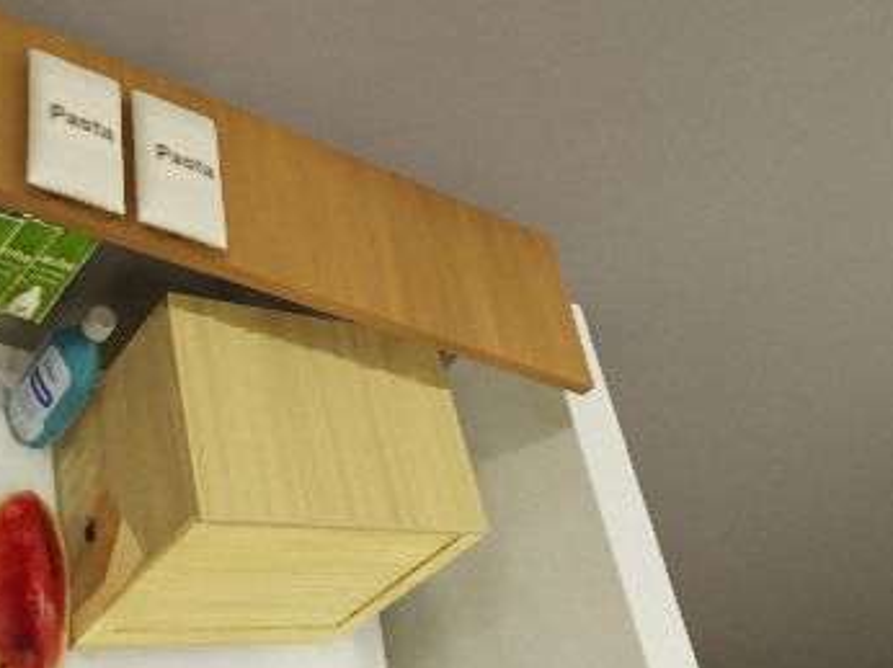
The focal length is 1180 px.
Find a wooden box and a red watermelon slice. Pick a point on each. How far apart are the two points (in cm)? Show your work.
Wooden box: at (249, 462), depth ≈ 131.7 cm
Red watermelon slice: at (27, 640), depth ≈ 135.2 cm
Gap in the image plane ≈ 32.7 cm
Depth gap = 135.2 - 131.7 = 3.5 cm
Straight-line distance = √(gap in the image plane² + depth gap²) = √(32.7² + 3.5²) = 32.9 cm
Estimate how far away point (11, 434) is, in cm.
159.8
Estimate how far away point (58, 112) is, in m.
1.210
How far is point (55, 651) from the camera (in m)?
1.405
